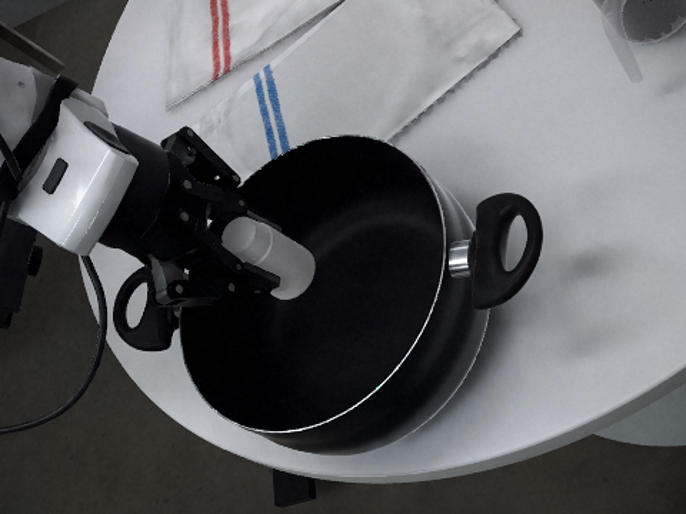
distance from camera to the small white bottle at 286,260?
a) 15.7 centimeters
b) 33.5 centimeters
c) 7.4 centimeters
d) 71.2 centimeters
Answer: d
Camera distance of the spot at 66,426?
a) 1114.7 centimeters
b) 202.5 centimeters
c) 631.3 centimeters
d) 357.5 centimeters
Answer: b
Looking at this photo, what's the depth of the large black pot at 415,304?
a) 80.2 centimeters
b) 52.2 centimeters
Answer: a
